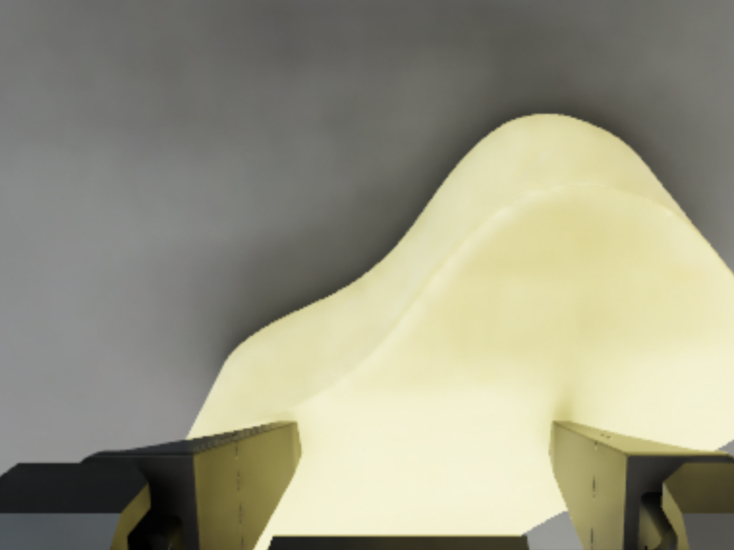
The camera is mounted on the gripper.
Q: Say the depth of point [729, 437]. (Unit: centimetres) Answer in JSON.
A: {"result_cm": 19.0}
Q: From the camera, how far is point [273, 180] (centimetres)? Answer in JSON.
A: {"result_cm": 23.5}
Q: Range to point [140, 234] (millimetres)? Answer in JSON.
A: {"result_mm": 257}
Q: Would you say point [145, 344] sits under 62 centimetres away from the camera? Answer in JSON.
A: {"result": true}
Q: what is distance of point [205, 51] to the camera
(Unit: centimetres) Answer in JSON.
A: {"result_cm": 21.2}
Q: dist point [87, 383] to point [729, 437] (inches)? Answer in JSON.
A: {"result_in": 10.9}
